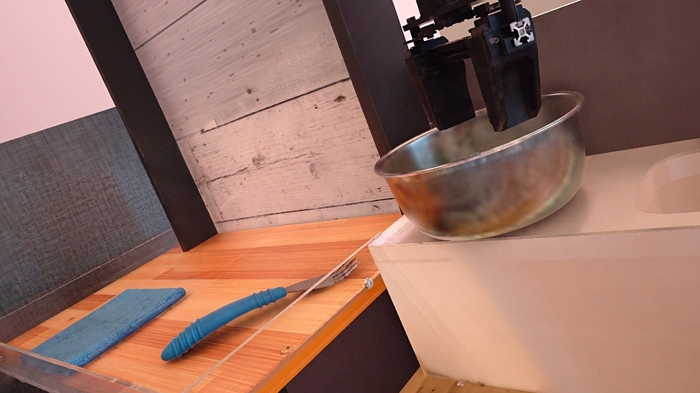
Depth estimate for pixel (692,34), please. (in cm)
27.7cm
Depth estimate for the blue cloth @ (92,327), please. (in cm)
43.4cm
What distance separates pixel (655,110) from the camera, in cm?
30.3cm
Which one is closer up, the fork @ (220,321) or pixel (204,86)?
the fork @ (220,321)
